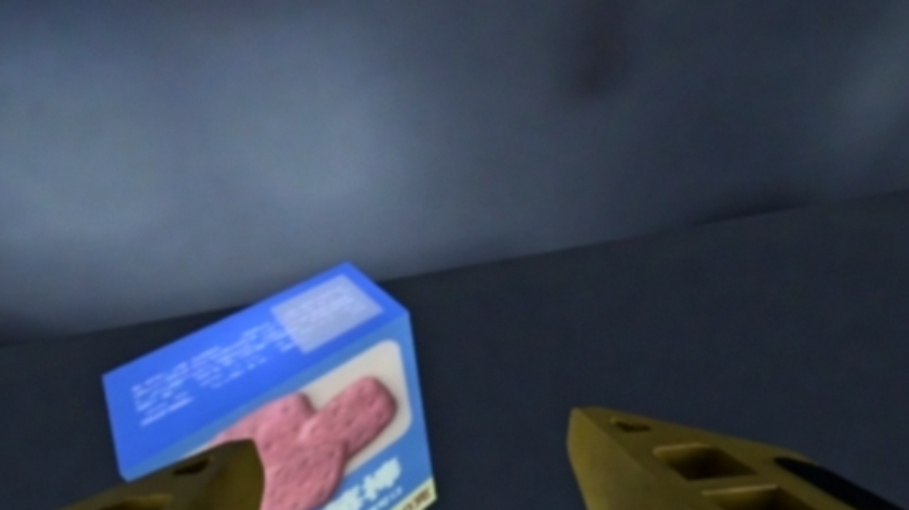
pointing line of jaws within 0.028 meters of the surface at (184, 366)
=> no
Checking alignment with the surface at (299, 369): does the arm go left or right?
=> left
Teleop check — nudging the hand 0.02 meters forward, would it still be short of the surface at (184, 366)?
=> yes
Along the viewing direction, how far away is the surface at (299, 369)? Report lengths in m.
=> approximately 0.122 meters
